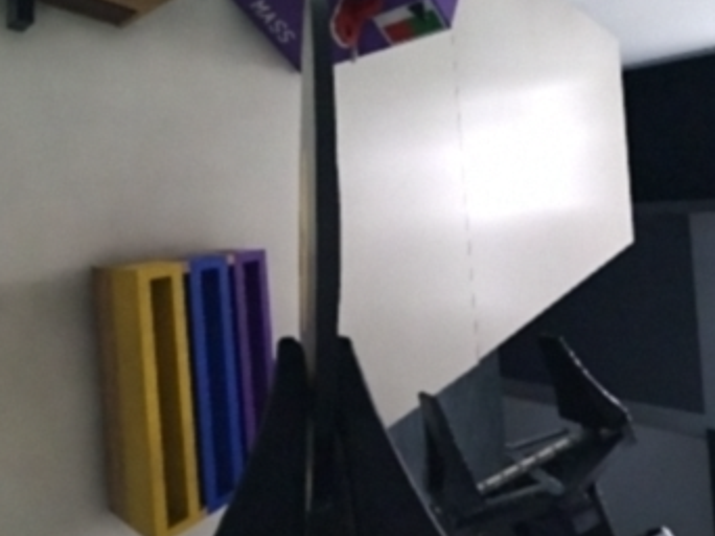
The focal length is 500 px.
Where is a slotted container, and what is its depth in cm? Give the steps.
Pixel: (212, 333)
Endpoints: (177, 253), (197, 523)
Size in pixels = √((197 - 177)² + (523 - 253)²) = 271 px
Actual size ≈ 17.4 cm
Distance from the camera = focal length × actual size / size in pixels = 500 × 17.4 / 271 = 32.1 cm
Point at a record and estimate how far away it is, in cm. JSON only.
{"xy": [325, 195], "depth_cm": 8.9}
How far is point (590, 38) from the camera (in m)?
1.433
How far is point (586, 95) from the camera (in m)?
1.363
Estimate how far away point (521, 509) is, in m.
0.333
